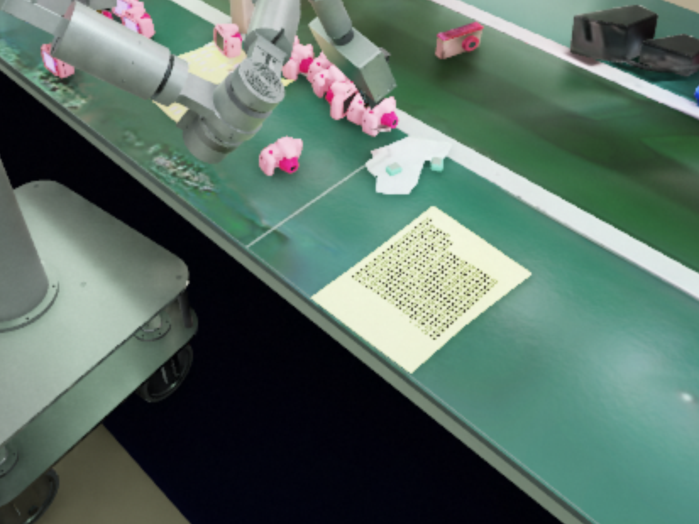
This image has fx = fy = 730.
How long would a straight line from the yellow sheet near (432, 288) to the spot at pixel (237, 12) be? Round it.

0.8 m

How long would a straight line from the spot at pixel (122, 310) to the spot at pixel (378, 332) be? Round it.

0.7 m

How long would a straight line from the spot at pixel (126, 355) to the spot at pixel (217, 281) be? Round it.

0.5 m

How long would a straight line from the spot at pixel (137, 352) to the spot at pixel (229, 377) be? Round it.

0.3 m

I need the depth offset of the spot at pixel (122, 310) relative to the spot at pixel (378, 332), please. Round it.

0.4 m

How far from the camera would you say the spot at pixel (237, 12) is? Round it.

1.5 m

